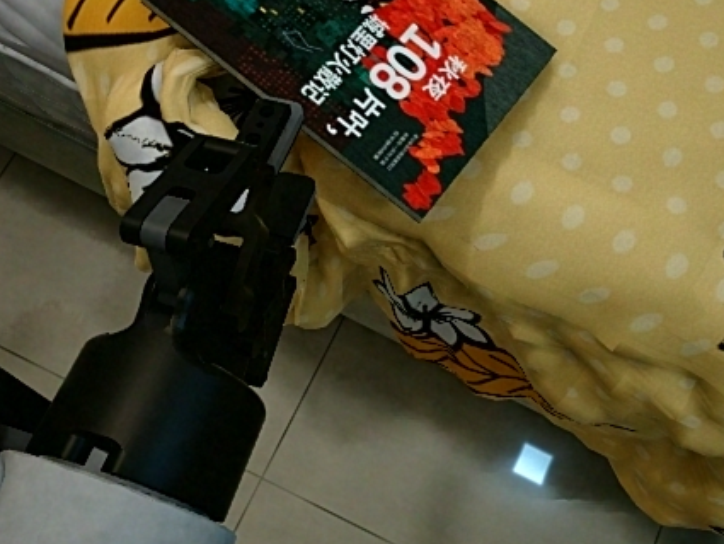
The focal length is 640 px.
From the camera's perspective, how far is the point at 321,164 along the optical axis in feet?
1.467

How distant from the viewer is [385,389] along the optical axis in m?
1.010

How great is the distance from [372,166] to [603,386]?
0.894 feet

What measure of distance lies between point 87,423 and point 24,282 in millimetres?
925

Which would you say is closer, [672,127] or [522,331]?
[672,127]

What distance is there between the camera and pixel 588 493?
98.8 centimetres

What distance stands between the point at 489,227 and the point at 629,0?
0.564 feet

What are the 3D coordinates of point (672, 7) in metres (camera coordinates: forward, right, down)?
(0.418, 0.202, -0.171)

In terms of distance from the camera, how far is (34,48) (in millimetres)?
530

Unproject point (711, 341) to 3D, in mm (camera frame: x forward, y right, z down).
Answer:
(421, 235, 47)

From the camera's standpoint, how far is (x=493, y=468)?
0.990 m

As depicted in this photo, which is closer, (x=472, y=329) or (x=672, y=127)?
(x=672, y=127)

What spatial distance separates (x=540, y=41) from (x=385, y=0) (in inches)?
3.94

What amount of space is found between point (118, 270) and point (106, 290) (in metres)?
0.037

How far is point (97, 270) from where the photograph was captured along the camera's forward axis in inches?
40.60

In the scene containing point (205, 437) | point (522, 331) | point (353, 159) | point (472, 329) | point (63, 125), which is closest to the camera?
point (205, 437)

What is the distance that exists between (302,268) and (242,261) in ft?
0.986

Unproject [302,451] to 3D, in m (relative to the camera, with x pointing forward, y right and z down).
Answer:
(0.981, -0.092, 0.278)

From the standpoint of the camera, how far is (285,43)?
38.3cm

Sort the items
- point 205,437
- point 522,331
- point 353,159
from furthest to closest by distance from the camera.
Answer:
point 522,331 > point 353,159 > point 205,437

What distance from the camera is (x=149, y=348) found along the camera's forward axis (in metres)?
0.221

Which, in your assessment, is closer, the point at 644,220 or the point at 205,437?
the point at 205,437

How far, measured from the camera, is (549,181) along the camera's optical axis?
419 mm
